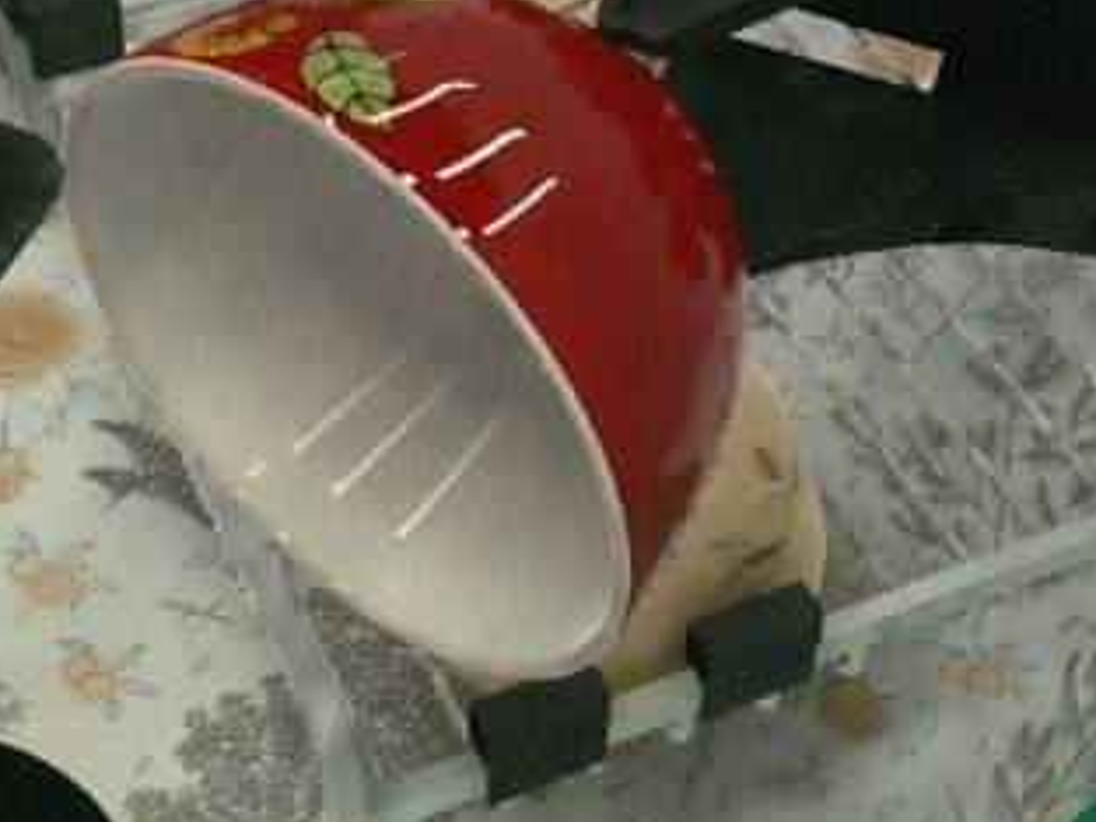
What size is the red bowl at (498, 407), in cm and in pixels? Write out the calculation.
Physical size ~ 10.1 cm
Edge pixels: (182, 28), (685, 531)
Size in pixels = sqrt((685 - 182)**2 + (531 - 28)**2) = 711 px
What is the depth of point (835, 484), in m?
0.660
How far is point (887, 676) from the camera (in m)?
0.609
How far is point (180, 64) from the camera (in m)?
0.313
